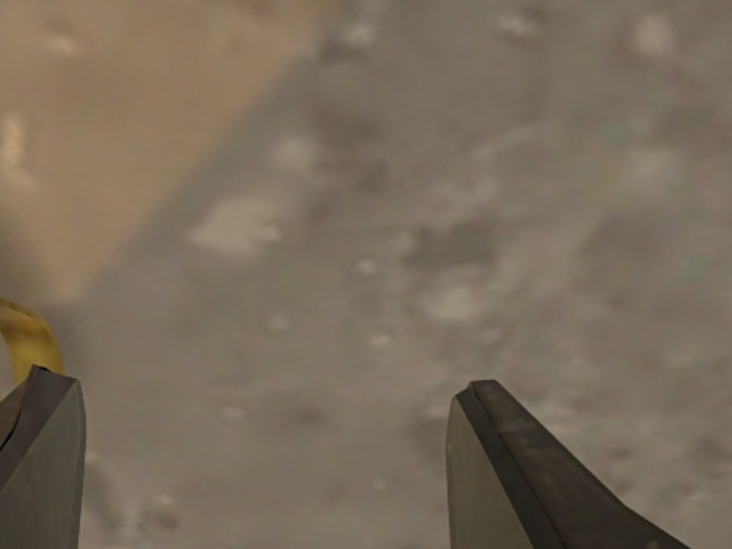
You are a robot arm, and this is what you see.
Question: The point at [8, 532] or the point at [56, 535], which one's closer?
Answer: point at [8, 532]

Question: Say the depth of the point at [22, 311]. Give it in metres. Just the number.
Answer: 0.278

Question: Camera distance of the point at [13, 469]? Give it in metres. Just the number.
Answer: 0.110

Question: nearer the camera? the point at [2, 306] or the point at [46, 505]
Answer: point at [46, 505]

